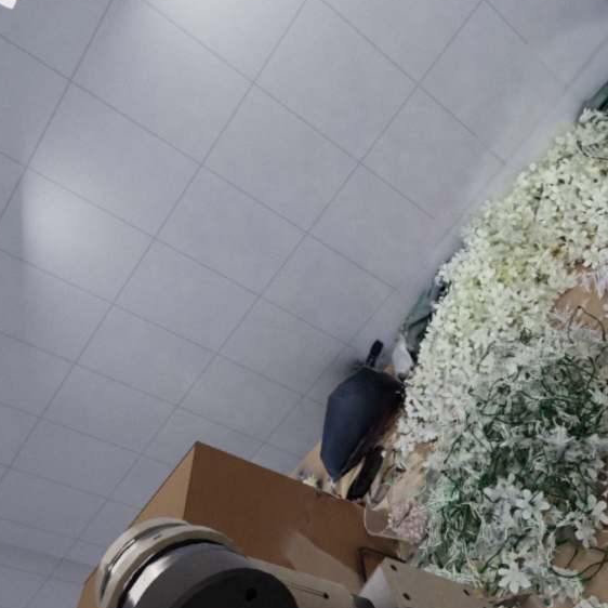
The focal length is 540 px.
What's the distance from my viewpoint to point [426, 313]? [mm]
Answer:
Looks like 964 millimetres.
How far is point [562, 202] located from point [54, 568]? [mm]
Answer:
roughly 1357 millimetres
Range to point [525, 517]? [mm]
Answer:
The depth is 572 millimetres.
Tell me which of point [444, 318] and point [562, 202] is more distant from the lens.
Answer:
That would be point [444, 318].
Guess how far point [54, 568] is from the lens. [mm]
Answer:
1338 millimetres.
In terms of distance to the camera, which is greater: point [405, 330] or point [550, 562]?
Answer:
Point [405, 330], I'd say.
